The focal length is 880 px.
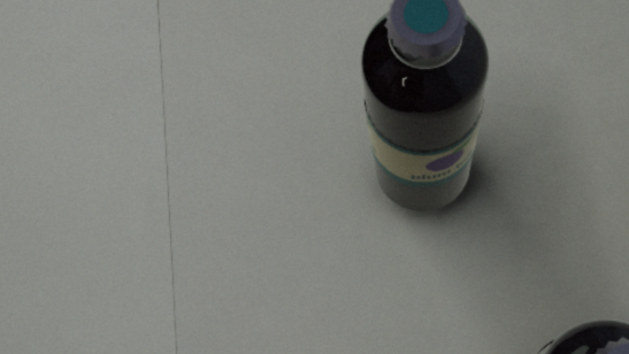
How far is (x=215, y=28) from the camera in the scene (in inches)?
20.54

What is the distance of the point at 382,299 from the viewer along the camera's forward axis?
463 mm

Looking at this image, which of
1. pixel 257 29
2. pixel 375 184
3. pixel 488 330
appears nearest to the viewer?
pixel 488 330

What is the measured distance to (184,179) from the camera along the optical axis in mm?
495

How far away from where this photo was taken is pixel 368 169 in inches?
19.09

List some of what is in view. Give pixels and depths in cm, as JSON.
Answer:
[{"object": "bottle", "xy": [414, 71], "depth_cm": 33.0}]

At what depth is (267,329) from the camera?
0.46m

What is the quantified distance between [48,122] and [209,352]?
16.5 cm

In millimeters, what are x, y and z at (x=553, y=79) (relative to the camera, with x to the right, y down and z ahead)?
(135, -55, 489)

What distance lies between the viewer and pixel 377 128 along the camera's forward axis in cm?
37.9

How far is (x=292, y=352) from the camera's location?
0.46m

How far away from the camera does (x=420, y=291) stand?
0.46 m

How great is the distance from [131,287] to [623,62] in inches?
11.78

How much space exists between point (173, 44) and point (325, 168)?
12.1 centimetres

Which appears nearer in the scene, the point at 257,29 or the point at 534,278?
the point at 534,278

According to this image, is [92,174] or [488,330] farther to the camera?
[92,174]

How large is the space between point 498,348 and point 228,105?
7.92 inches

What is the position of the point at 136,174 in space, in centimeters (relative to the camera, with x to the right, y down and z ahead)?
(-10.0, -0.2, 49.9)
